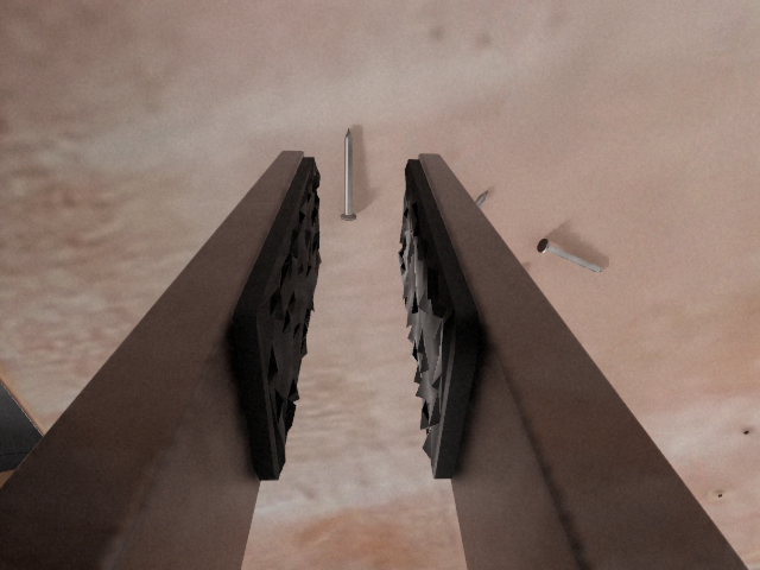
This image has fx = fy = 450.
Measure the gap from the fingertips to the silver nail seen at (347, 170). Tell me briefly.
Something like 3.6 cm.
Work out how much the end effector should move sideways and vertically to point at point (185, 230). Tell me briefly.
Translate 5.1 cm to the left and 1.9 cm down.
Relative to the gripper, how far over to the left or right is point (149, 154)? Tell me briefly.
It's 5.6 cm to the left.
How far are the gripper fingertips from point (344, 163)? Tell me briefly.
Roughly 3.7 cm.
Find the distance between point (185, 230) and the camera. Tell me briefly.
12.9 cm.
Teleop check — nudging the hand 1.8 cm forward, would it still be short of point (149, 154)?
Yes.
